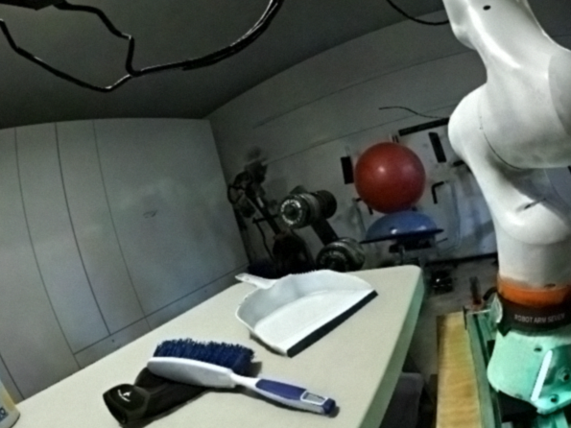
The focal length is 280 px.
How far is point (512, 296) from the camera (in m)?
0.241
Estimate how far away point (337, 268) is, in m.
1.030
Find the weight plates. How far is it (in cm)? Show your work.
Pixel: (305, 206)
Edge pixels: (305, 192), (309, 225)
Size in pixels = sqrt((309 - 305)^2 + (225 - 192)^2) = 33 px
Physical size: about 12.3 cm
Depth = focal length * physical size / size in pixels = 280 * 12.3 / 33 = 104.4 cm
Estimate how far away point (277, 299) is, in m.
0.608
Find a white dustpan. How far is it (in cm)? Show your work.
Pixel: (281, 320)
Edge pixels: (236, 317), (356, 311)
Size in pixels = sqrt((356 - 236)^2 + (317 - 311)^2) = 120 px
Physical size: about 22.0 cm
Depth = focal length * physical size / size in pixels = 280 * 22.0 / 120 = 51.3 cm
